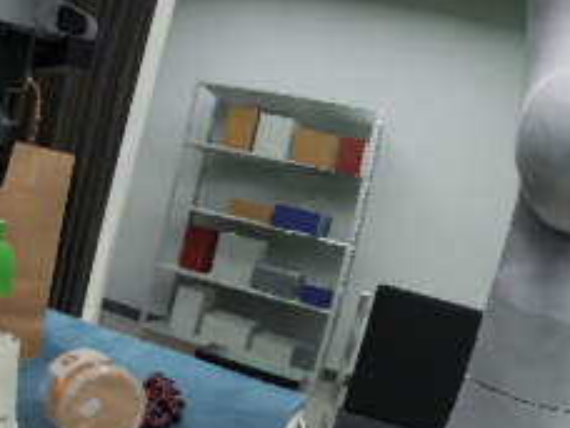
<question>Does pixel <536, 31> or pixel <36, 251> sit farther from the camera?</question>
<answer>pixel <36, 251></answer>
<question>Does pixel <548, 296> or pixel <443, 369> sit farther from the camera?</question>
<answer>pixel <443, 369></answer>
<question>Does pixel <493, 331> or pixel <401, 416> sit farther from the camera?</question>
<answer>pixel <401, 416></answer>
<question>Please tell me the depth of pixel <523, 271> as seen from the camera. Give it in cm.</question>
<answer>45.1</answer>
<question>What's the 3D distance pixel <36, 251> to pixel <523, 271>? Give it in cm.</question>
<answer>52.3</answer>
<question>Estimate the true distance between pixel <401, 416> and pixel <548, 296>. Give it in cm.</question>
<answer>89.4</answer>
